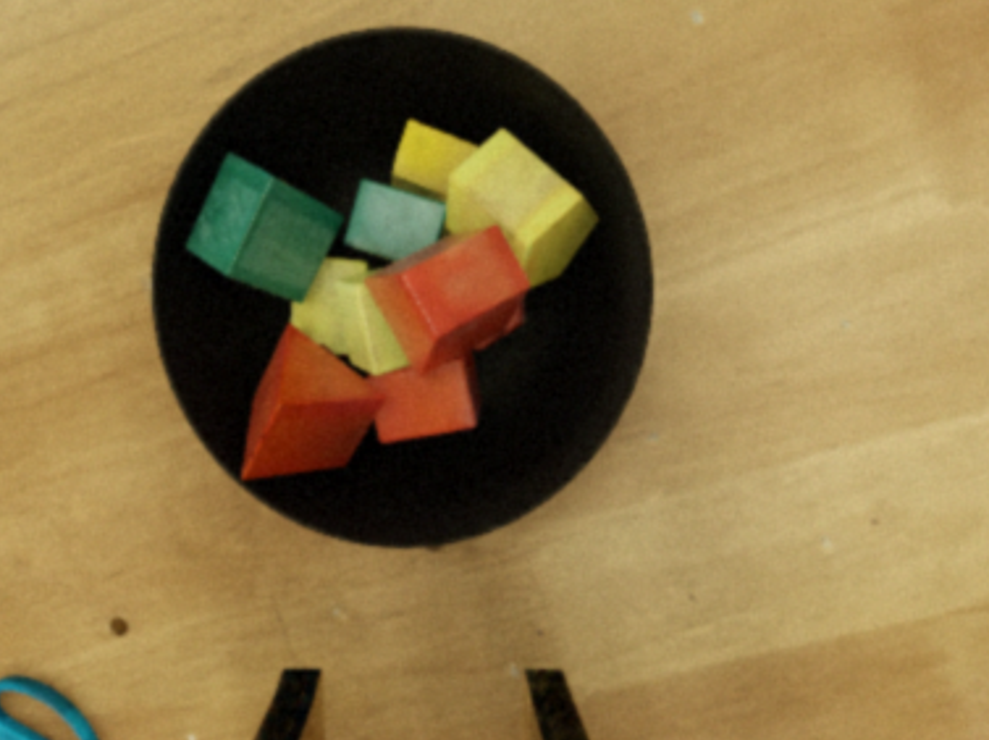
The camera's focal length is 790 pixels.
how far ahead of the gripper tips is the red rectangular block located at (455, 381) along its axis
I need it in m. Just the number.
0.163
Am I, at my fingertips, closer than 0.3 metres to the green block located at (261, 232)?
Yep.
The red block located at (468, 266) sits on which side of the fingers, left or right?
right
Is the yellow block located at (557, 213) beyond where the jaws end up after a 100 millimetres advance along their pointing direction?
Yep.
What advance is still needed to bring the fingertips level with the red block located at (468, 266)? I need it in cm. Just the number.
13.8
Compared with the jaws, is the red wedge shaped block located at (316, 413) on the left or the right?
left
